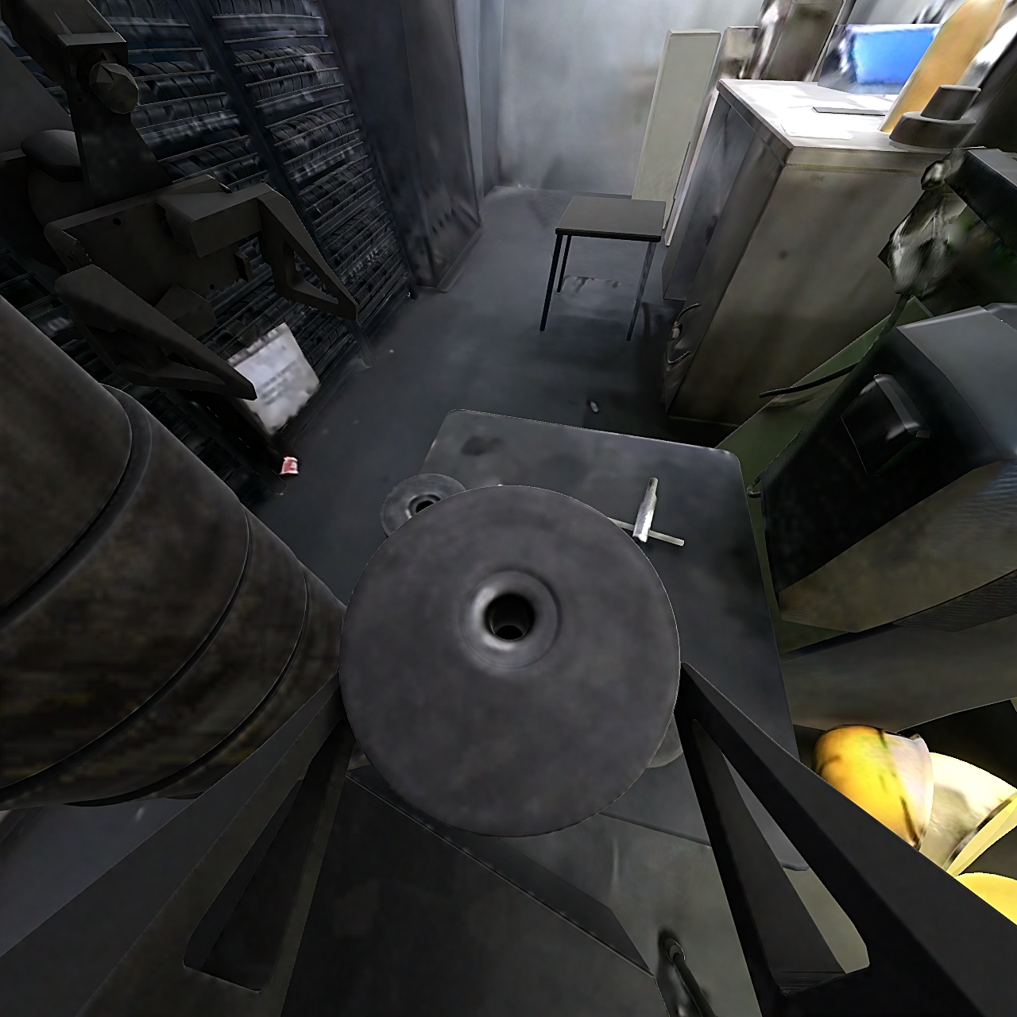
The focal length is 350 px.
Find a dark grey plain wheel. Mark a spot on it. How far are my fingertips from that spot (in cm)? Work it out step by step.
Where the fingertips would meet: at (517, 674), depth: about 11.2 cm
Dark grey plain wheel: at (435, 611), depth: about 10.3 cm
Ahead = object depth - fingertip depth = 10.3 - 11.2 = -0.9 cm
Right of the fingertips: about -2.5 cm
Down from the fingertips: about -2.3 cm
Distance = sqrt(ahead^2 + right^2 + down^2) = sqrt((-0.9)^2 + (-2.5)^2 + (-2.3)^2) = 3.5 cm
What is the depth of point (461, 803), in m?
0.078
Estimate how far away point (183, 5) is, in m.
0.796
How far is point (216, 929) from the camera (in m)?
0.430
